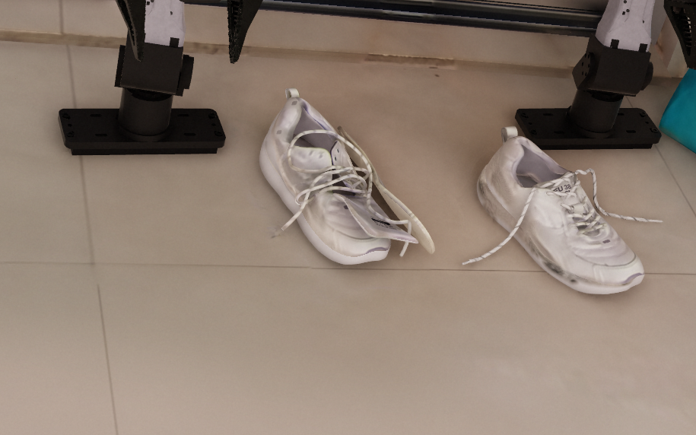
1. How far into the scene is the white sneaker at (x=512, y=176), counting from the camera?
1.94 m
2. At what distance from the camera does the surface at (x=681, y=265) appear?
1.97 m
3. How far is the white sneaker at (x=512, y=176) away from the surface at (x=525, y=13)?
0.51 m
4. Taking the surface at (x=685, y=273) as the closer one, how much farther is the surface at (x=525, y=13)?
0.41 m
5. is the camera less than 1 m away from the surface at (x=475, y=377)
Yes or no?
No
